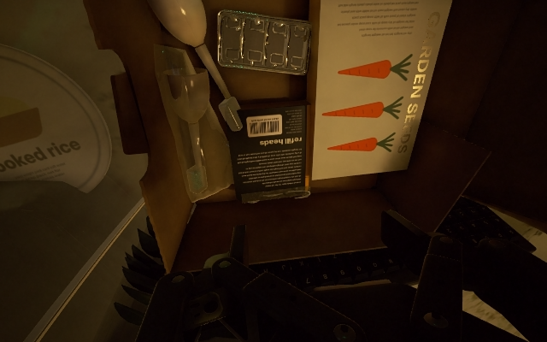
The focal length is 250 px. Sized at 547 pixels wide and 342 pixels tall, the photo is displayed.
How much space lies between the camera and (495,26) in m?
0.23

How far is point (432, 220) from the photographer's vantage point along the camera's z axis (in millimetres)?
240

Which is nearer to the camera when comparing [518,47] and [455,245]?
[455,245]

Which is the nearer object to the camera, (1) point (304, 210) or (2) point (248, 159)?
(2) point (248, 159)

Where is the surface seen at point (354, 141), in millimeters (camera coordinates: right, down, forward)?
(82, -30, 250)

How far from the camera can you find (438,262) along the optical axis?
0.301 feet

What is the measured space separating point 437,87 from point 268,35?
0.19m

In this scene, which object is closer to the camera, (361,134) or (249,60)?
(249,60)

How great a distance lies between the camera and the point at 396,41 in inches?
8.19

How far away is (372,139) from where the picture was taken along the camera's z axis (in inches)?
9.92

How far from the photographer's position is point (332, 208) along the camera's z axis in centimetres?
28.7

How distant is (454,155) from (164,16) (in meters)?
0.27

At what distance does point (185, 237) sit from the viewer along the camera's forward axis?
24.8 centimetres

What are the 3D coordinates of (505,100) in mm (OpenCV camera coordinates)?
(234, -71, 249)

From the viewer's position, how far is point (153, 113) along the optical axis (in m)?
0.19

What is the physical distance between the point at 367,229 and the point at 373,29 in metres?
0.18

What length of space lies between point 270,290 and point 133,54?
168 mm

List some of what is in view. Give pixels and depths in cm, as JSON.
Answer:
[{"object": "clear blade tray", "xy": [279, 43], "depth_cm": 21.4}, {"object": "small black carton", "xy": [266, 132], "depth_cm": 24.2}]
